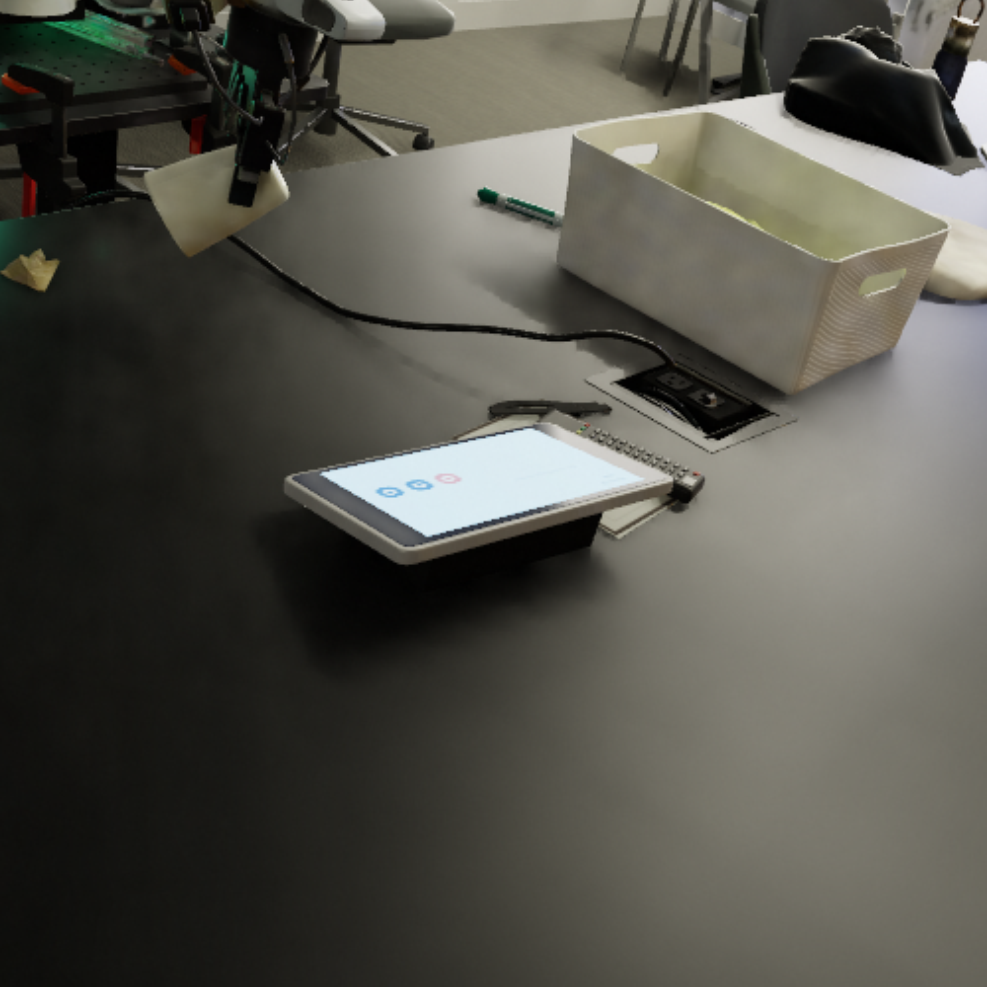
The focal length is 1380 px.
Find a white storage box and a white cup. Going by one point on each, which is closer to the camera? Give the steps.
White storage box: pixel (676, 255), depth ≈ 154.9 cm
White cup: pixel (198, 186), depth ≈ 124.0 cm
Depths: 124.0 < 154.9
Closer to the camera: white cup
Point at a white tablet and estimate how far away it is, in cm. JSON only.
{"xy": [510, 500], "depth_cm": 108.9}
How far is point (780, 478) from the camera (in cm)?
137.9
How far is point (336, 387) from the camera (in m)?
1.302
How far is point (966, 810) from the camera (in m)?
1.032
